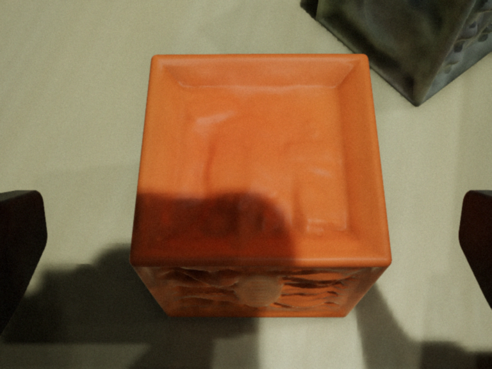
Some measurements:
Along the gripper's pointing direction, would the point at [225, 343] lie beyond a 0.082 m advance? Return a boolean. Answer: false
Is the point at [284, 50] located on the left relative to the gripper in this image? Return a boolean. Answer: false
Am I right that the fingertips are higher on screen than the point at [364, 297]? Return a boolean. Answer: true
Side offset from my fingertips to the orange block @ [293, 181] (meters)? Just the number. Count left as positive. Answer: -0.01
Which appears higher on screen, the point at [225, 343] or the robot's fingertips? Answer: the robot's fingertips
